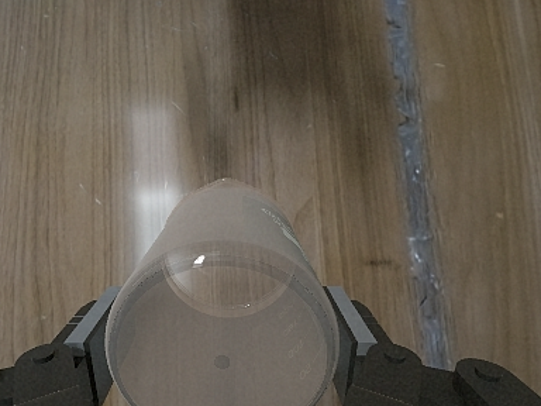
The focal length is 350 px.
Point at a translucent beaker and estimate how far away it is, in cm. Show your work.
Pixel: (212, 377)
Edge pixels: (138, 263), (328, 386)
Span in pixels = sqrt((328 - 138)^2 + (386 - 263)^2) = 226 px
True span ≈ 6.4 cm
Distance from the camera = focal length * true span / span in pixels = 350 * 6.4 / 226 = 9.9 cm
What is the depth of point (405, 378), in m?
0.076
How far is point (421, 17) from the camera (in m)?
0.287
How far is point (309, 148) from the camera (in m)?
0.272
